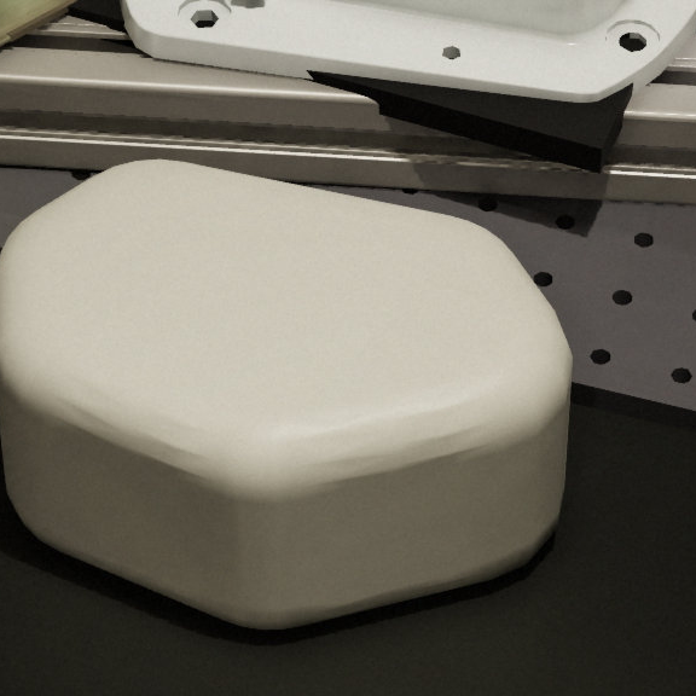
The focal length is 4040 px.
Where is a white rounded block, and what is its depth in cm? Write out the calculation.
Pixel: (324, 338)
Edge pixels: (231, 623), (318, 188)
Size in the image = sqrt((318 - 231)^2 + (623 - 188)^2) = 444 px
Real size ≈ 12.8 cm
Distance from the camera = focal length * real size / size in the image = 4040 * 12.8 / 444 = 116.5 cm
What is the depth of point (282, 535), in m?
1.131
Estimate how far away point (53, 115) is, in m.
1.279
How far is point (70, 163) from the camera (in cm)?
128.0
